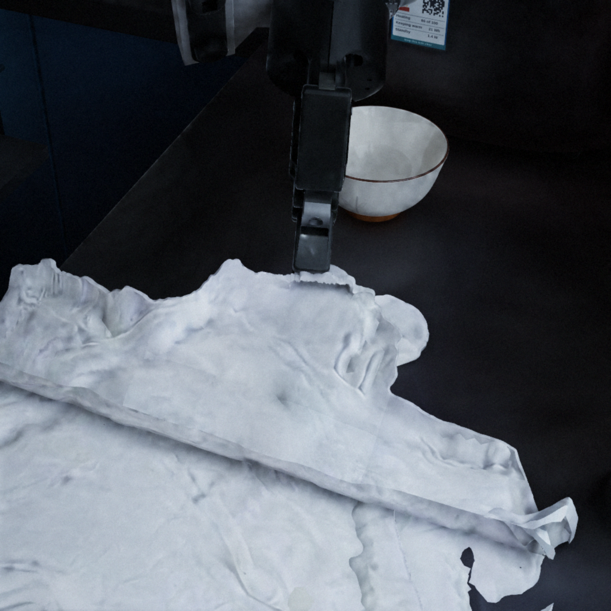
Seen from the camera, of the spot at pixel x=175, y=274 and the spot at pixel x=27, y=578 the further one is the spot at pixel x=175, y=274.
The camera is separated from the spot at pixel x=596, y=600 by 581 mm.
The spot at pixel x=441, y=73 appears at a camera distance of 850 mm.
The z-distance from the camera to the spot at pixel x=97, y=393 is 620 mm.
Looking through the camera, the spot at pixel x=147, y=563 is about 580 mm away.
The scene depth at the spot at pixel x=31, y=184 is 1376 mm.
The direct distance between the spot at pixel x=175, y=274 and the spot at pixel x=27, y=578 works out to 280 mm.
